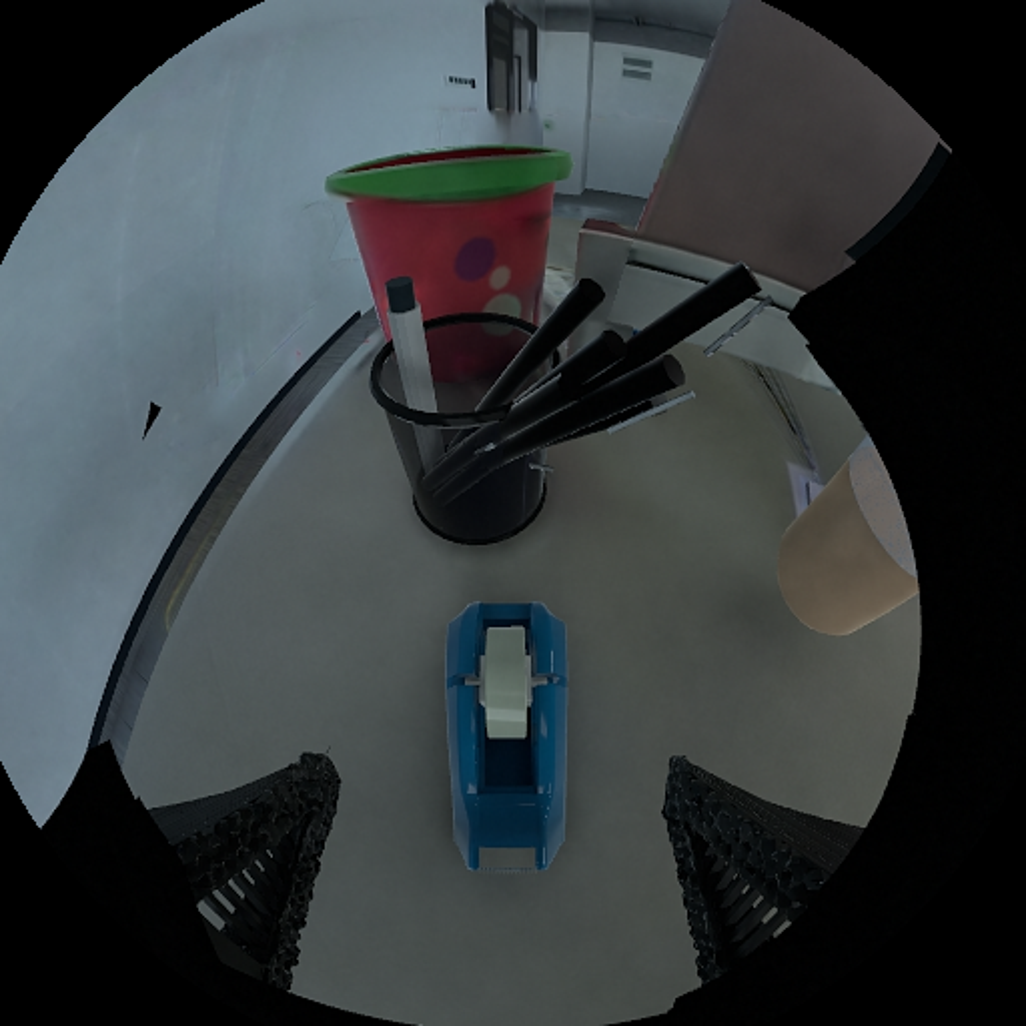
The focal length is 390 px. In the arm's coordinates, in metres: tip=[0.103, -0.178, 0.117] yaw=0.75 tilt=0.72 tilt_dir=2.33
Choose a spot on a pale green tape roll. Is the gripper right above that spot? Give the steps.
Pale green tape roll: pixel (499, 674)
Where the gripper would land: (504, 768)
Offset right in the image: about -0.001 m
Offset up in the image: about 0.036 m
Image right, in the arm's axes = (cos(yaw), sin(yaw)) = (cos(0.75), sin(0.75)) = (0.732, 0.682)
Image up, in the arm's axes = (-sin(yaw), cos(yaw)) = (-0.682, 0.732)
Move = offset right * image right + offset up * image up = -0.001 * (0.732, 0.682) + 0.036 * (-0.682, 0.732) = (-0.025, 0.026) m
Goal = tip + move = (0.103, -0.178) + (-0.025, 0.026) = (0.078, -0.152) m
Distance to move = sqrt((-0.025)^2 + 0.026^2) = 0.036 m
Lined up (within 0.02 m)? 0.036 >= 0.02, so no
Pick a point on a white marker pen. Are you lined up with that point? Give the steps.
White marker pen: pixel (417, 357)
Where the gripper would land: (504, 768)
Offset right in the image: about -0.041 m
Offset up in the image: about 0.165 m
Image right, in the arm's axes = (cos(yaw), sin(yaw)) = (cos(0.75), sin(0.75)) = (0.732, 0.682)
Image up, in the arm's axes = (-sin(yaw), cos(yaw)) = (-0.682, 0.732)
Move = offset right * image right + offset up * image up = -0.041 * (0.732, 0.682) + 0.165 * (-0.682, 0.732) = (-0.143, 0.093) m
Goal = tip + move = (0.103, -0.178) + (-0.143, 0.093) = (-0.040, -0.085) m
Distance to move = sqrt((-0.143)^2 + 0.093^2) = 0.171 m
Lined up (within 0.02 m)? 0.171 >= 0.02, so no
